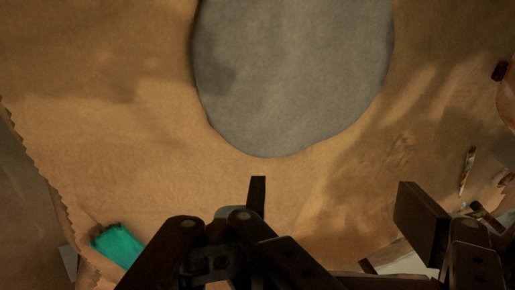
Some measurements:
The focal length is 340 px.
the green package lateral displacement from the jaws - left: 6.4 inches
the spot at <277, 166> lateral displacement from the jaws - left: 0.7 inches
the green package offset from the gripper tips along pointing direction - 3.7 inches
the green package above/below tool axis (wrist cam) - down: 3.6 inches
